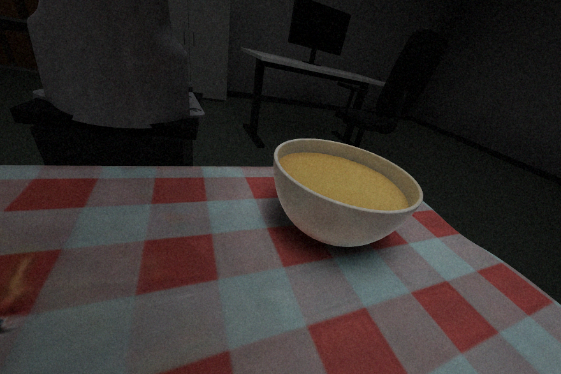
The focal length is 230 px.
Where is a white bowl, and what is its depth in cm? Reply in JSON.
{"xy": [342, 222], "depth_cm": 13.9}
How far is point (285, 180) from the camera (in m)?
0.148
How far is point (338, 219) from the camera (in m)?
0.139
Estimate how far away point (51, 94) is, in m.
0.255
